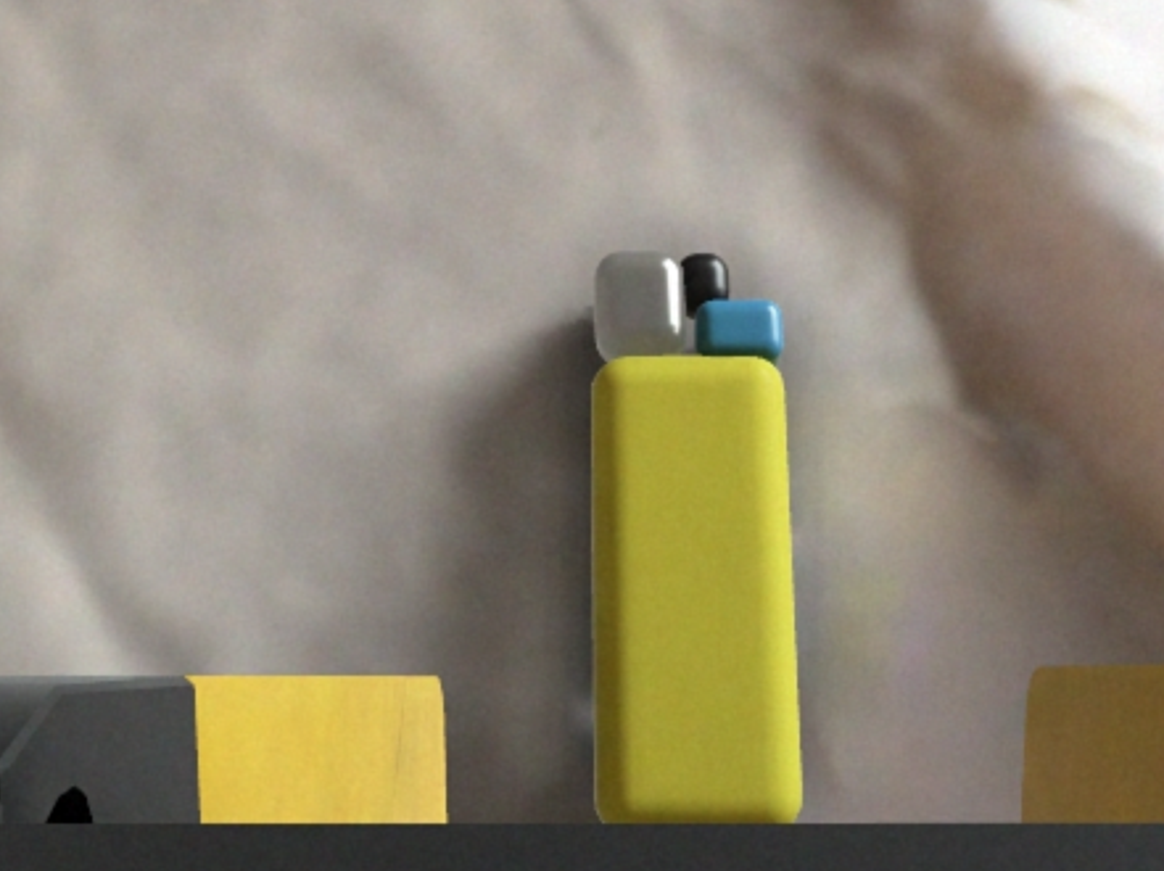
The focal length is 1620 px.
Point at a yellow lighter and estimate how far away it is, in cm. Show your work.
Position in the image: (700, 518)
Edge pixels: (591, 538), (791, 536)
Span in the image = √((791 − 591)² + (538 − 536)²) = 200 px
Physical span ≈ 2.1 cm
Distance = focal length × physical span ÷ span in the image = 1620 × 2.1 ÷ 200 = 17.0 cm
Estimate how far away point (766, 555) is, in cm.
16.7
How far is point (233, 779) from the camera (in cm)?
6.6
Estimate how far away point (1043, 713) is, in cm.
11.7
